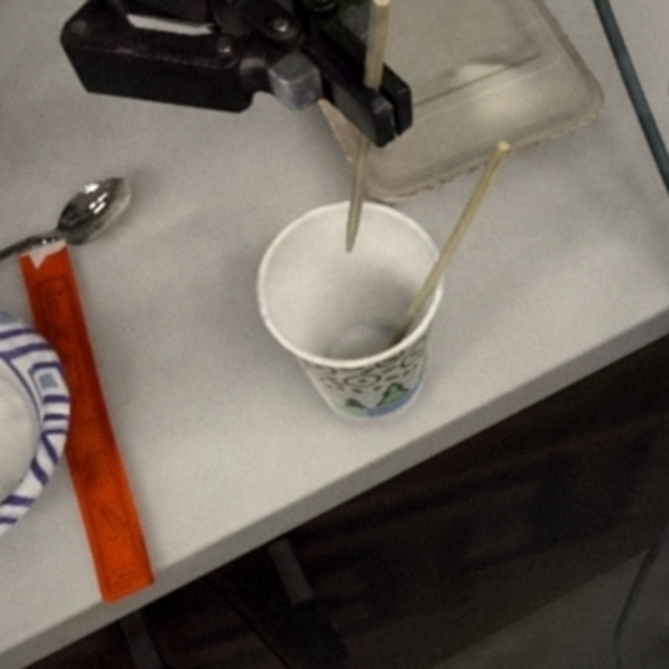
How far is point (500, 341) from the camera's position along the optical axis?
659 millimetres

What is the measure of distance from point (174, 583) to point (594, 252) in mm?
301

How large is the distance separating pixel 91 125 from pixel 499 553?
0.526m

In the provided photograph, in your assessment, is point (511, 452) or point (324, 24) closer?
point (324, 24)

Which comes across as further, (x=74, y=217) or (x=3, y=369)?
(x=74, y=217)

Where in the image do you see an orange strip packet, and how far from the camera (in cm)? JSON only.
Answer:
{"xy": [39, 270], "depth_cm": 70.8}

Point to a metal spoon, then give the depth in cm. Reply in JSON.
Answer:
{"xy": [88, 223], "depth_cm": 72.4}

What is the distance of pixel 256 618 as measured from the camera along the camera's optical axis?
0.856 m

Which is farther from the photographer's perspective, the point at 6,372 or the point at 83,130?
the point at 83,130

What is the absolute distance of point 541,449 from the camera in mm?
836

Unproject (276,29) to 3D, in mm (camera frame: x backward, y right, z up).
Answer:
(-364, -18, 96)

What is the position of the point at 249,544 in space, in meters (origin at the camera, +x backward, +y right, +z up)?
(-0.659, -0.046, -0.115)

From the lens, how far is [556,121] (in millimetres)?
663

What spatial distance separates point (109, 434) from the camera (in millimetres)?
658

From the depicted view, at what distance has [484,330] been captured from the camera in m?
0.663

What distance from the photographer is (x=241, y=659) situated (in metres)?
0.929

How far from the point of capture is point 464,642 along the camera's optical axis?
1.308 metres

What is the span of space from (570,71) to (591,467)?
1.289 feet

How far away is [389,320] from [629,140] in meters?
0.192

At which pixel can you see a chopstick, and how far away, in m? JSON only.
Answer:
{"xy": [372, 79], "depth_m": 0.350}
